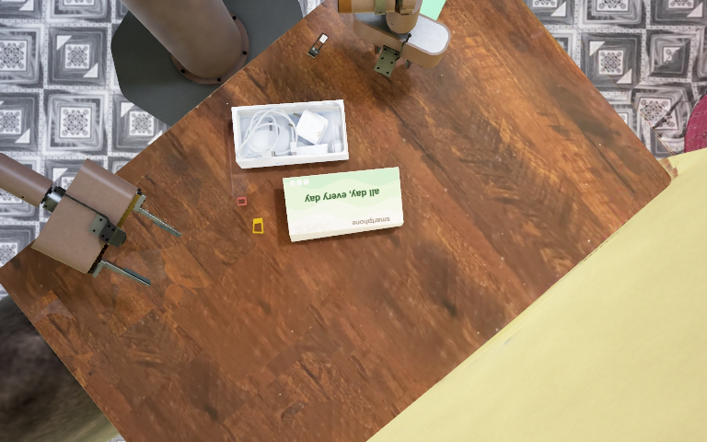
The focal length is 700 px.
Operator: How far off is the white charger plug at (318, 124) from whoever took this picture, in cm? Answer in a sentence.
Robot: Seen from the camera, the white charger plug at (318, 124) lies at a depth of 114.9 centimetres.
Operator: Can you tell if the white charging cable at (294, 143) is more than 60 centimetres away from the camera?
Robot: yes
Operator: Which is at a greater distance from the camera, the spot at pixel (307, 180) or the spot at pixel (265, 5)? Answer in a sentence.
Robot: Between the spot at pixel (307, 180) and the spot at pixel (265, 5), the greater distance from the camera belongs to the spot at pixel (265, 5).
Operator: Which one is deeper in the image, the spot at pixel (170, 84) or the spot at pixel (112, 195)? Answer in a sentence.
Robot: Out of the spot at pixel (112, 195) and the spot at pixel (170, 84), the one further from the camera is the spot at pixel (170, 84).
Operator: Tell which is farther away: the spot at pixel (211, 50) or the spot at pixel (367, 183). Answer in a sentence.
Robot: Of the spot at pixel (211, 50) and the spot at pixel (367, 183), the one farther from the camera is the spot at pixel (211, 50).
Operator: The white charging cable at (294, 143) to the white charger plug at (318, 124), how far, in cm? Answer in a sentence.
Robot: The white charging cable at (294, 143) and the white charger plug at (318, 124) sit about 5.1 centimetres from each other.
